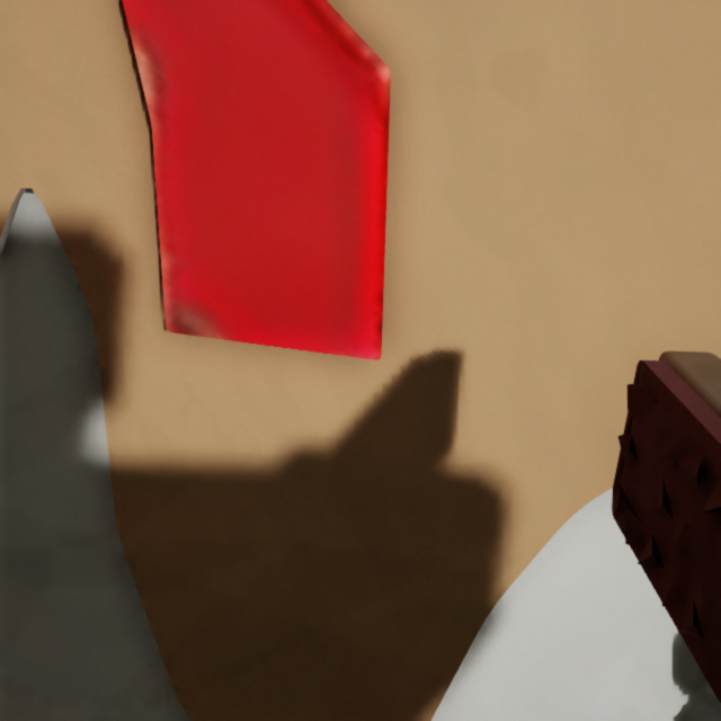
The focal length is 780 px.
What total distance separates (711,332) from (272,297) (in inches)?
2.84

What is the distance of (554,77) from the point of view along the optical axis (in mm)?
110

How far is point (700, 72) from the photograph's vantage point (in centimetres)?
11.2

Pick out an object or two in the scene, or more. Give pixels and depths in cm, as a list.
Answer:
- red tile shard (304, 268): 11.3 cm

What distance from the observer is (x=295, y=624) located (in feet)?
0.479

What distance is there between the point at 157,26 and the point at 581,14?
2.25 inches

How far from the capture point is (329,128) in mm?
106

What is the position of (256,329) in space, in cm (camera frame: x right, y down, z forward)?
(-1.6, -0.5, 11.7)

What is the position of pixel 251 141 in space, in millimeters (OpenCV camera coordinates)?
(-15, -30, 106)

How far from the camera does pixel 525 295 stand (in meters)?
0.123

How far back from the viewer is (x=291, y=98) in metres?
0.104

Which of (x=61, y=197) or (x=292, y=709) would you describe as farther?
(x=292, y=709)

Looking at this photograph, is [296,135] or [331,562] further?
[331,562]

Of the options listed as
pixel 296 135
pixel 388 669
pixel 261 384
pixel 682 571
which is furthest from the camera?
pixel 388 669

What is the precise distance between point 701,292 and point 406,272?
4.8 centimetres

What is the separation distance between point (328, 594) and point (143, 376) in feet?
0.175

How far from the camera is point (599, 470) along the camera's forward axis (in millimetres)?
137

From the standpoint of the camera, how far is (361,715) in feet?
0.513
